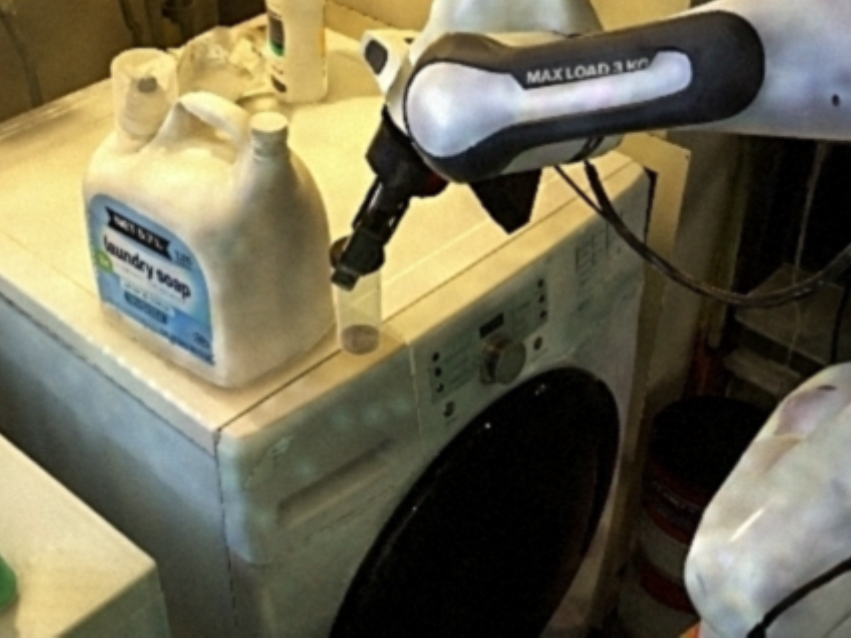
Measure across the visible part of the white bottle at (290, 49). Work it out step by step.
Physical size ~ 7.9 cm
Opposite edges: (267, 50), (326, 48)
Size in the image = sqrt((326 - 267)**2 + (50 - 48)**2) = 59 px
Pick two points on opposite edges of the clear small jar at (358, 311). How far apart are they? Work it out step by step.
Physical size ~ 4.0 cm
Opposite edges: (337, 311), (380, 311)
Size in the image = 380 - 337 = 43 px
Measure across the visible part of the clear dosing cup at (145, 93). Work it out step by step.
Physical size ~ 8.0 cm
Opposite edges: (142, 48), (149, 134)
Size in the image = sqrt((149 - 142)**2 + (134 - 48)**2) = 86 px
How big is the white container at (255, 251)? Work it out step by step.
Physical size ~ 27.5 cm
Opposite edges: (182, 96), (237, 386)
Size in the image = sqrt((237 - 182)**2 + (386 - 96)**2) = 295 px
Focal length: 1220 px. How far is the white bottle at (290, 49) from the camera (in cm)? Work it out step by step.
Depth = focal length * physical size / size in the image = 1220 * 7.9 / 59 = 163.4 cm
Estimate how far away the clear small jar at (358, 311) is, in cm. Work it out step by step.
Depth = focal length * physical size / size in the image = 1220 * 4.0 / 43 = 113.5 cm
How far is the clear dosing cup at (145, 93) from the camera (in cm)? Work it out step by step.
Depth = focal length * physical size / size in the image = 1220 * 8.0 / 86 = 113.5 cm
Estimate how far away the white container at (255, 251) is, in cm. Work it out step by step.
Depth = focal length * physical size / size in the image = 1220 * 27.5 / 295 = 113.7 cm
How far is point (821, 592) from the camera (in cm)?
74.2
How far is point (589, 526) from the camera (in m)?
1.733
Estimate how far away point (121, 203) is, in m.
1.125
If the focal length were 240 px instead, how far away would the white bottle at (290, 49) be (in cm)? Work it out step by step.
Depth = focal length * physical size / size in the image = 240 * 7.9 / 59 = 32.1 cm
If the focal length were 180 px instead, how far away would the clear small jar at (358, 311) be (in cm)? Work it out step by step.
Depth = focal length * physical size / size in the image = 180 * 4.0 / 43 = 16.7 cm
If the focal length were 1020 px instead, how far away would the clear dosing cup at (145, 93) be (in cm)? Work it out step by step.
Depth = focal length * physical size / size in the image = 1020 * 8.0 / 86 = 94.9 cm
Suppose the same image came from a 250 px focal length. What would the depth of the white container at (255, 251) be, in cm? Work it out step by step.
Depth = focal length * physical size / size in the image = 250 * 27.5 / 295 = 23.3 cm
